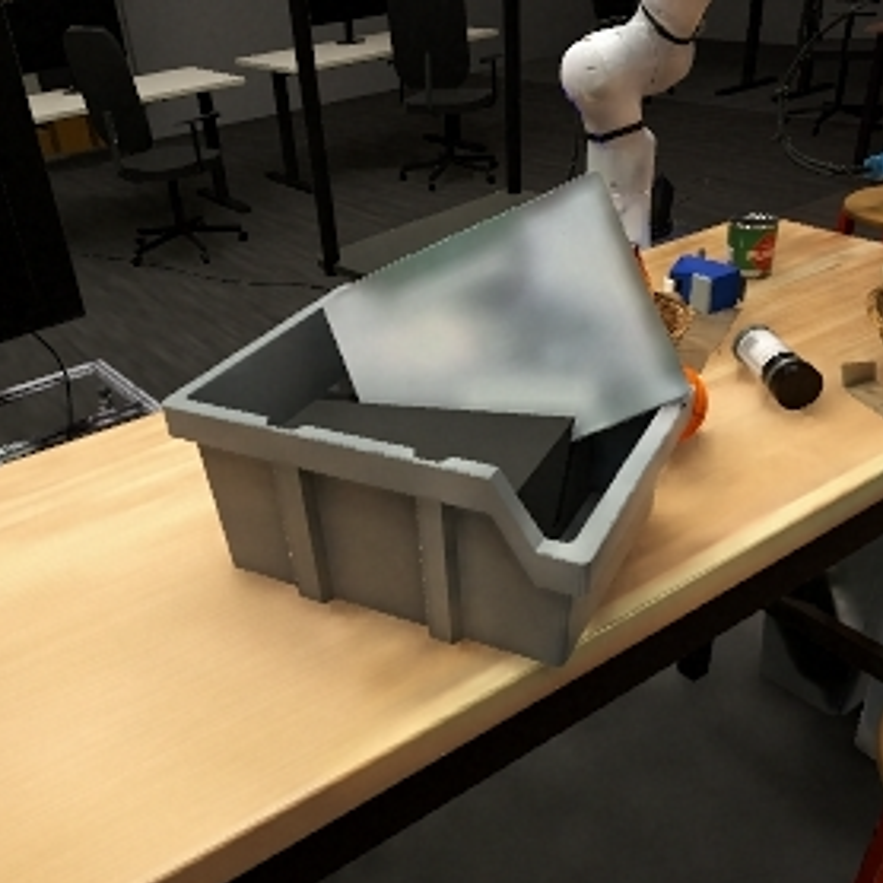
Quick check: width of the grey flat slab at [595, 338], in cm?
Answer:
16.8 cm
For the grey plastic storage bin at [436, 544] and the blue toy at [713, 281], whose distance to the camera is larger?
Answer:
The blue toy
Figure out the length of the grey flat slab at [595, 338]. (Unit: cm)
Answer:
26.1 cm
